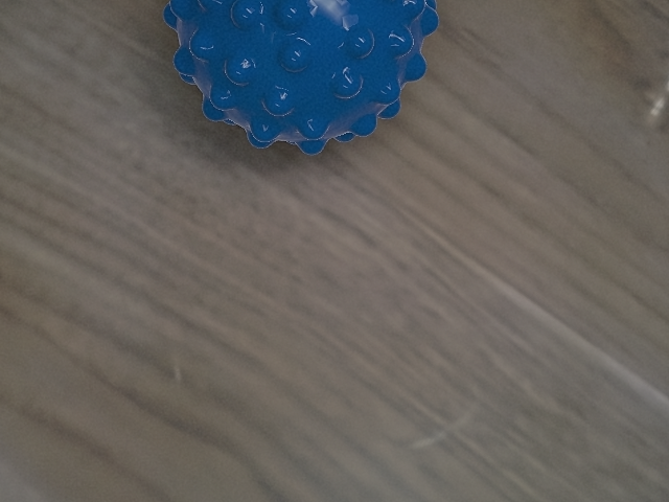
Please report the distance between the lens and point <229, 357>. I'd estimate 15.2 inches.
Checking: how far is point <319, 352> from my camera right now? Depth: 15.2 inches.
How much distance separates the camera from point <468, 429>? The depth is 15.0 inches.
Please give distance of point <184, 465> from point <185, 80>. About 3.5 inches, straight-line.
